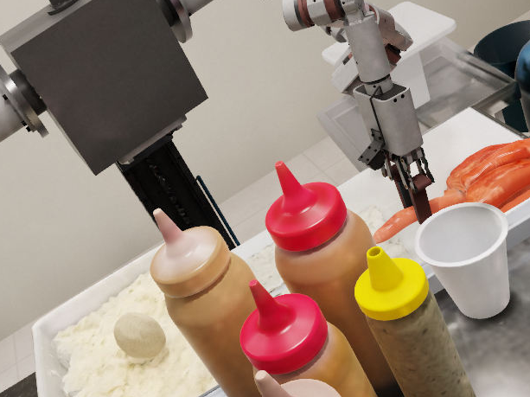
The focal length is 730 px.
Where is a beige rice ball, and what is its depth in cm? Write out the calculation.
Location: (134, 338)
Edge pixels: (120, 316), (158, 354)
Span in the image = sqrt((158 - 120)^2 + (354 - 316)^2) = 54 px
True span ≈ 8.1 cm
Depth = focal length * true span / span in the image = 730 * 8.1 / 54 = 109.5 cm
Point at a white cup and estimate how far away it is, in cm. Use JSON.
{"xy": [466, 261], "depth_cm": 54.6}
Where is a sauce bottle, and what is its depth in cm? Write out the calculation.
Location: (419, 356)
Edge pixels: (396, 380), (458, 354)
Span in the image = sqrt((458 - 396)^2 + (380 - 354)^2) = 67 px
True span ≈ 4.6 cm
Depth = focal length * true span / span in the image = 730 * 4.6 / 67 = 50.1 cm
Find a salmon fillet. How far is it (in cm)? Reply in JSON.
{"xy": [396, 224], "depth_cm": 103.2}
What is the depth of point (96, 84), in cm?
133.0
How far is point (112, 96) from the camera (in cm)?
135.2
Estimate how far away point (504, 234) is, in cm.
55.0
